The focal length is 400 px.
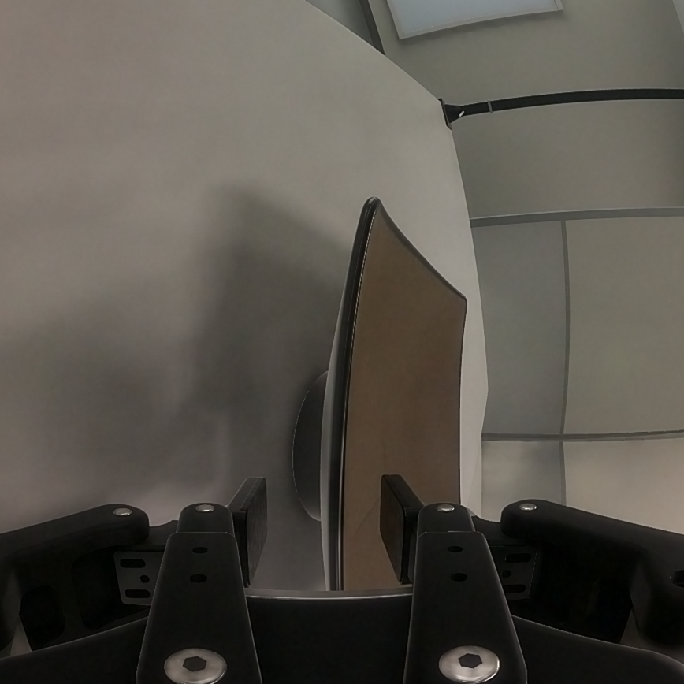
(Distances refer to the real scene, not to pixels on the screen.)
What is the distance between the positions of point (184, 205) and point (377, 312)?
3.98 inches

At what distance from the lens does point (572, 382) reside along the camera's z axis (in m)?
1.466

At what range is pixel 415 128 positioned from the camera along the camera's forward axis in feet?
1.611

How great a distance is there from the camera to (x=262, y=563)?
0.538 ft

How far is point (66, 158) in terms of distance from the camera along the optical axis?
88 millimetres

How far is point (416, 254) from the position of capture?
19.5 centimetres

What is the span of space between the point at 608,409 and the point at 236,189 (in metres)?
1.802

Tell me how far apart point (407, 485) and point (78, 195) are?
13.0 centimetres

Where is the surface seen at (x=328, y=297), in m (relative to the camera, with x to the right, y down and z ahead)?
(-0.008, -0.026, 0.234)

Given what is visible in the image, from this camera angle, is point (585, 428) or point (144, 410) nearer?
point (144, 410)

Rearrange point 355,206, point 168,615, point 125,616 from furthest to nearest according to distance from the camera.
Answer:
point 355,206 → point 125,616 → point 168,615

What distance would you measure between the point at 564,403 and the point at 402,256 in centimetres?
166.2

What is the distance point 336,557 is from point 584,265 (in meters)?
1.488

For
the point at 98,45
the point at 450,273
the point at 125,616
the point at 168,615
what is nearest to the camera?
the point at 168,615

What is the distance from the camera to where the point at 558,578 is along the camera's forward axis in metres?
0.066

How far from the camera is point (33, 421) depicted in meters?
0.081

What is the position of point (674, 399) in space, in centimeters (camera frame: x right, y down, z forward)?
(144.9, 26.1, 129.0)

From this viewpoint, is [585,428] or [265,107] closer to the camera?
[265,107]

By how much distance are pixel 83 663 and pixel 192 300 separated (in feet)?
0.408

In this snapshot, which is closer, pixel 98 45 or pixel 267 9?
pixel 98 45

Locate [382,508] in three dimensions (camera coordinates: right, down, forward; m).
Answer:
(0.014, 0.054, 0.121)

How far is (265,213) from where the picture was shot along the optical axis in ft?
0.587

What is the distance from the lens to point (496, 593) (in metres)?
0.040
